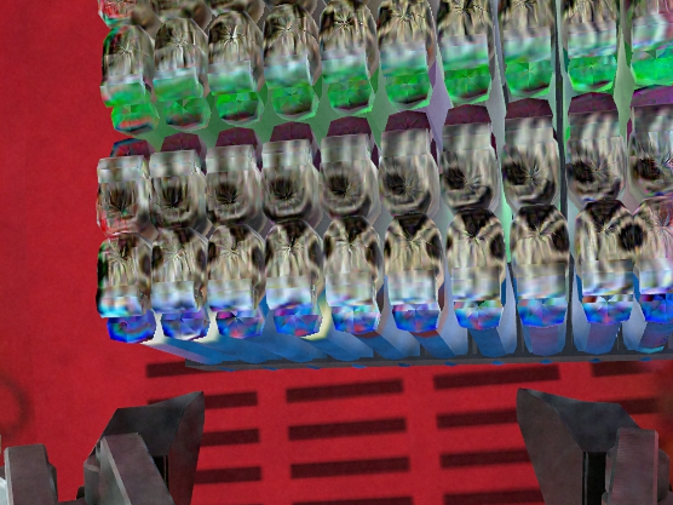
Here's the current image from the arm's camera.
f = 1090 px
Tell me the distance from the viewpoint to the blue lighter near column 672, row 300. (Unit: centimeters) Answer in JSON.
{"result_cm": 21.3}
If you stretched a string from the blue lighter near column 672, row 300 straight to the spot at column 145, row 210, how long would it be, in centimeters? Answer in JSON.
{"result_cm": 11.2}
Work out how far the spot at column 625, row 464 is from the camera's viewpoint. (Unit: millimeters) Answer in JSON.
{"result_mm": 140}
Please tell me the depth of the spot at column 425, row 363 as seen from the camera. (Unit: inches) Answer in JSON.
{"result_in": 11.5}
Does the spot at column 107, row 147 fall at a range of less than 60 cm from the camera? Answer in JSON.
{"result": true}
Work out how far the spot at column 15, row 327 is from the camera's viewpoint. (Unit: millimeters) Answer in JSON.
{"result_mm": 326}
